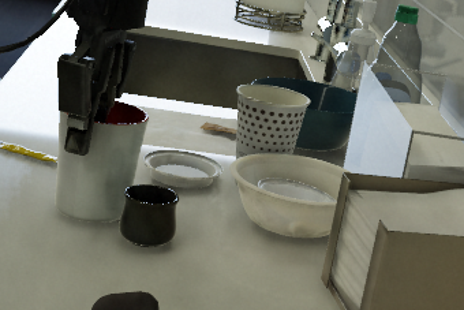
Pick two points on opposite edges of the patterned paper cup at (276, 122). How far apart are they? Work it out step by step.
True size ≈ 7.5 cm
Edges: (237, 122), (301, 122)
Size in pixels = 301 − 237 = 64 px
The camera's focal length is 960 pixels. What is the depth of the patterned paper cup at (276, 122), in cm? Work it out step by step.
Depth = focal length × true size ÷ size in pixels = 960 × 7.5 ÷ 64 = 112.5 cm
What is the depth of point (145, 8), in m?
0.90
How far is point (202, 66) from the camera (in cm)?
202.8
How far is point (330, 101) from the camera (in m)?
1.46
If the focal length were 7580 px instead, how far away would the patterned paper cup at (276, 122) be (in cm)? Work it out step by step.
Depth = focal length × true size ÷ size in pixels = 7580 × 7.5 ÷ 64 = 888.3 cm
